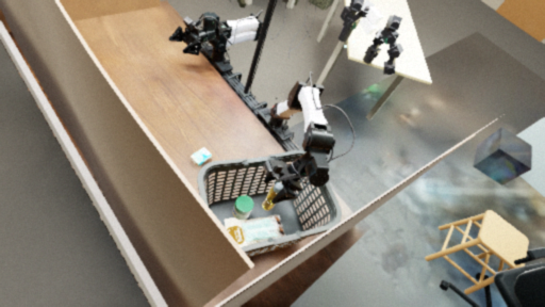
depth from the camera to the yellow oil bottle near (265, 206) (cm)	116.3
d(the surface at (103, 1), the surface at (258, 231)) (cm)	143.9
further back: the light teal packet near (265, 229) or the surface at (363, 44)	surface at (363, 44)
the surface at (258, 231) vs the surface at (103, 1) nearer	surface at (258, 231)
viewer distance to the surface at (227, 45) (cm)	152.1
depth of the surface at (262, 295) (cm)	103.5
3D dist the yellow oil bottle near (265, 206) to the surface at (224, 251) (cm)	84.3
